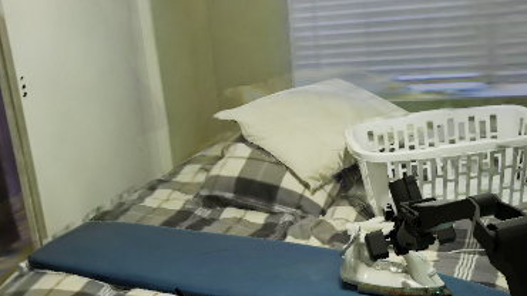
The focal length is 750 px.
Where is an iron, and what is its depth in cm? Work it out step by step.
Location: (366, 273)
Opposite edges: (344, 258), (451, 293)
Size in pixels = √((451 - 344)² + (293 - 258)²) = 113 px
Physical size ≈ 25.2 cm
Depth = focal length · physical size / size in pixels = 750 · 25.2 / 113 = 167.3 cm
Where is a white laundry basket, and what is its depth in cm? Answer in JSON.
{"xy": [372, 168], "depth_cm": 219.6}
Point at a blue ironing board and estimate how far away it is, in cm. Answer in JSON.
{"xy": [131, 258], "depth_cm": 209.4}
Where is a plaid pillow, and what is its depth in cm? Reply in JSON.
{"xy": [257, 181], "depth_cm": 242.0}
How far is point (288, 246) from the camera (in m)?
2.060
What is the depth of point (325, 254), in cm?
199.3
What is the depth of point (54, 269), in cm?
212.8
